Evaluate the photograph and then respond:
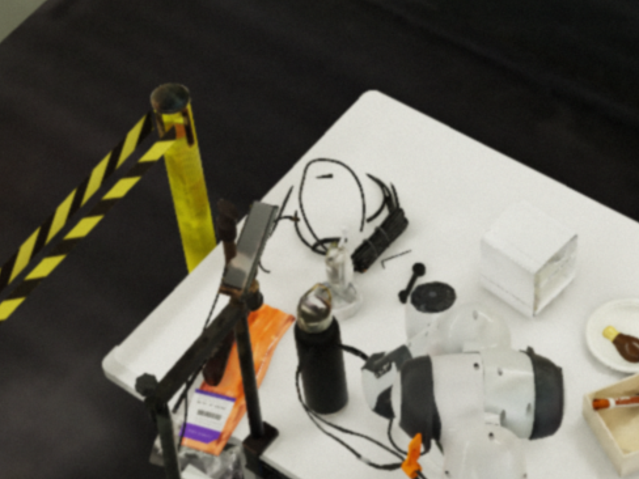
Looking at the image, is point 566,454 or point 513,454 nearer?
point 513,454

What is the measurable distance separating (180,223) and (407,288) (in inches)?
19.27

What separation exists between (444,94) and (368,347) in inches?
59.40

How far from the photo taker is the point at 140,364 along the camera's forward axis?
2996 millimetres

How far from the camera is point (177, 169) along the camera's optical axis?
3136 mm

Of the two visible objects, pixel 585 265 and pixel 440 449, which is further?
pixel 585 265

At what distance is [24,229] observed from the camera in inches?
165.47

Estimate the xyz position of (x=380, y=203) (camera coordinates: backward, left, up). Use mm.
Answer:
(-3176, -110, 65)

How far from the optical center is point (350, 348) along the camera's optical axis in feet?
8.992

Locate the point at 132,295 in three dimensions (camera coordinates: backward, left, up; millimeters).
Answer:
(-4058, 434, -130)

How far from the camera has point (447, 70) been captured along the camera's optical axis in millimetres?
4424

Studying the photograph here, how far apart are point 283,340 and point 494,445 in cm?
95.5

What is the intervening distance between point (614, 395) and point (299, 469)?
52.7 cm

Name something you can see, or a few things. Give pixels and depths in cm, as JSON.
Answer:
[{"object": "coiled black cable", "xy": [360, 266], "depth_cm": 306.9}, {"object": "white box", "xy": [525, 242], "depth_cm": 292.1}]

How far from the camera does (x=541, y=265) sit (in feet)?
9.484

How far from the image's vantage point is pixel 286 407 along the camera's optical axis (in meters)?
2.922

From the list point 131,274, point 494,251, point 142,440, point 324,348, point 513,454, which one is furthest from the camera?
point 131,274

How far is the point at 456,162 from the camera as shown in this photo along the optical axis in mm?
3222
